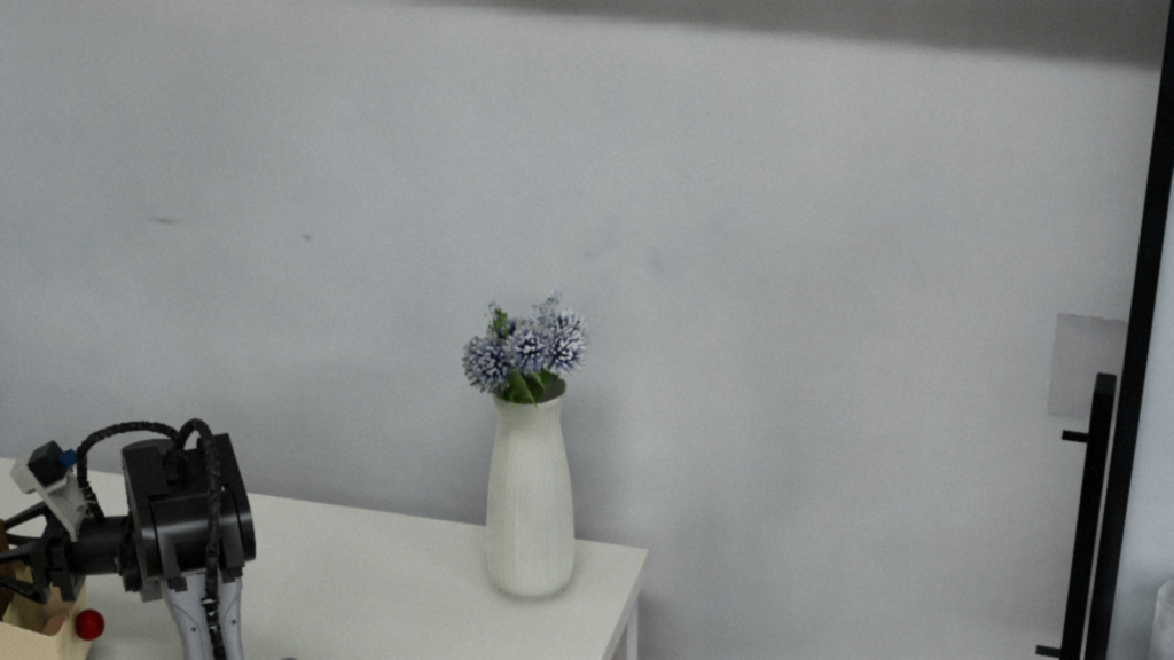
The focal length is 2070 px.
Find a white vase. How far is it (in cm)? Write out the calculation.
Pixel: (525, 558)
Edges: (488, 485), (570, 485)
Apparent size = 570 - 488 = 82 px
Physical size ≈ 8.7 cm
Depth = focal length × physical size / apparent size = 2070 × 8.7 / 82 = 219.6 cm
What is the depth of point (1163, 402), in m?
1.823
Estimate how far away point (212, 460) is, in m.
1.696
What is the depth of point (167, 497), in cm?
176.5
